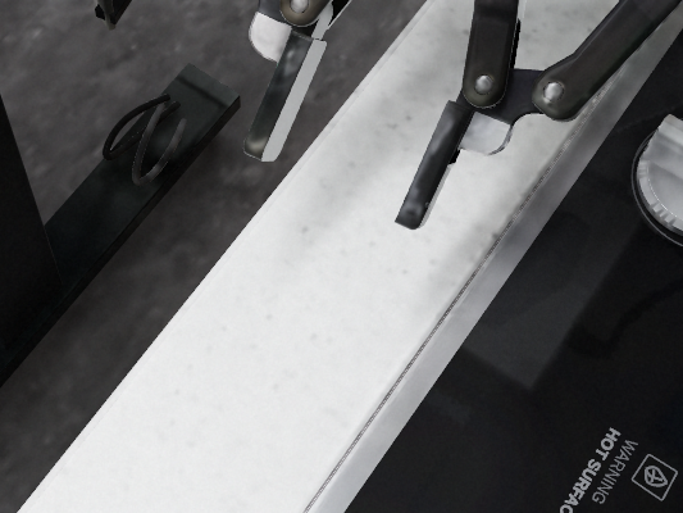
Q: Which is the closer of the two, the point at (540, 427) or the point at (197, 145)?
A: point at (540, 427)
Q: Estimate the true distance between the point at (287, 64) and the point at (518, 177). Give it in centimeters. Digits only.
A: 10.3
Q: I want to know how far the point at (518, 177) is from the camera. Give it in centimeters. Digits only.
A: 47.0
Q: what depth is the point at (595, 113) at
Give it in centimeters. Digits only.
A: 47.6
Q: Work out how far the point at (652, 141) is from the camera's viewpoint. Give it in centimeters. Digits only.
A: 45.3
Q: For this image, determine the depth of the point at (436, 222). Give it in centimeters. Digits only.
A: 46.1
Q: How far away does the point at (287, 64) sit from the point where this was shot? Give it in centimeters. Digits only.
A: 40.2
